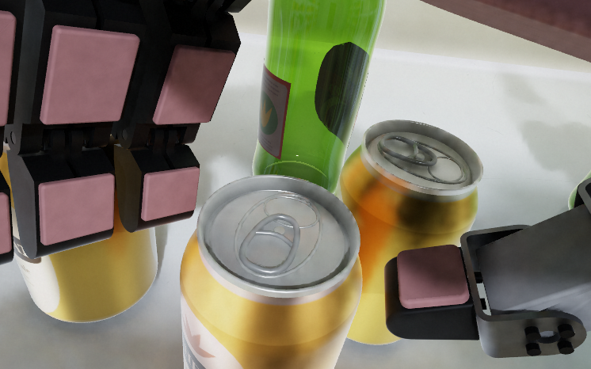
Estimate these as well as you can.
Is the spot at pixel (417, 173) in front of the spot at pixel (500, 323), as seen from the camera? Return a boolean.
False

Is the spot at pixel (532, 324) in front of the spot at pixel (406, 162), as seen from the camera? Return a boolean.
True

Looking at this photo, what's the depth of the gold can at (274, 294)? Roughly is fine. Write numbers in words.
Twelve centimetres

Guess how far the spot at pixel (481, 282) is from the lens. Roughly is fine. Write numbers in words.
Thirteen centimetres

